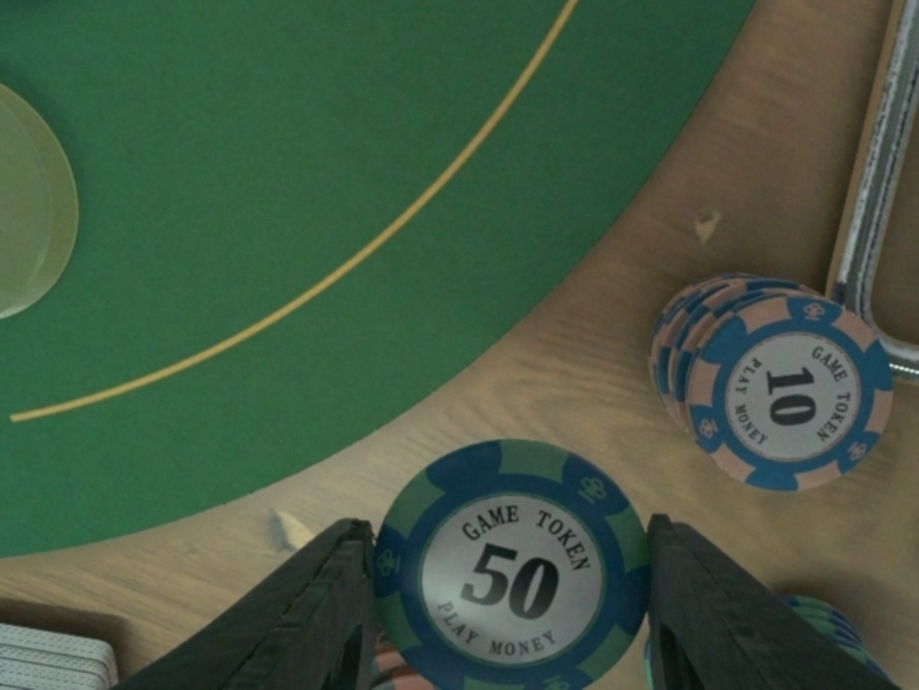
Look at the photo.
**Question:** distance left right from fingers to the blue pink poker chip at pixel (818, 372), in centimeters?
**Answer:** 5.9 cm right

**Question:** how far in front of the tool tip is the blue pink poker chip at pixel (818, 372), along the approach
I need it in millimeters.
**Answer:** 37 mm

